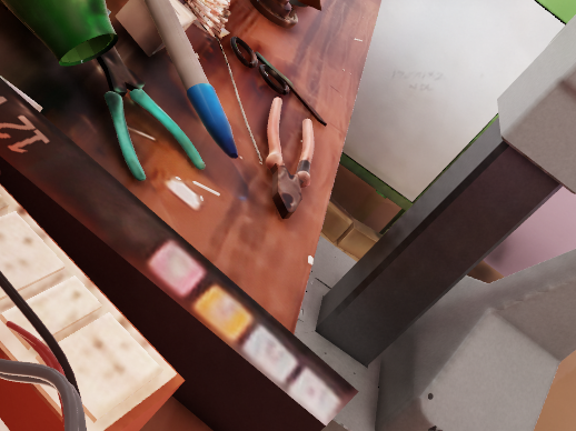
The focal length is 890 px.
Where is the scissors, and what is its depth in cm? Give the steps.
Position in the image: (265, 68)
Opposite edges: (230, 41), (323, 119)
Apparent size = √((323 - 230)² + (119 - 41)²) = 121 px
True size ≈ 13.2 cm
Distance from the camera = focal length × true size / apparent size = 890 × 13.2 / 121 = 97.1 cm
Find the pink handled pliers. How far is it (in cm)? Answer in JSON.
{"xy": [284, 188], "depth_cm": 79.0}
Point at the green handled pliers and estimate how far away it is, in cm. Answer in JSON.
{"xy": [118, 82], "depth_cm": 73.5}
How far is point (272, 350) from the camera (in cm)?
53.3
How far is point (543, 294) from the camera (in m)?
1.509
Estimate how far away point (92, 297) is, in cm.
45.9
